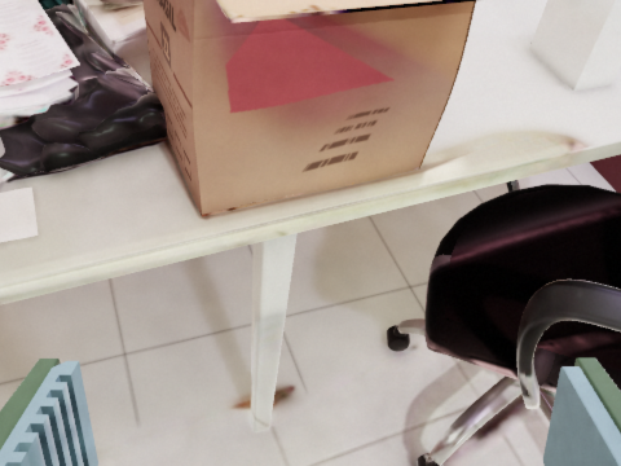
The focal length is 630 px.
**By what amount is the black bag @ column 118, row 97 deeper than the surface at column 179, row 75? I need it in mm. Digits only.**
187

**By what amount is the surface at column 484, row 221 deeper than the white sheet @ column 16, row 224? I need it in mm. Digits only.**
414

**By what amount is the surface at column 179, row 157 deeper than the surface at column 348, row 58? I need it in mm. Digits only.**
126

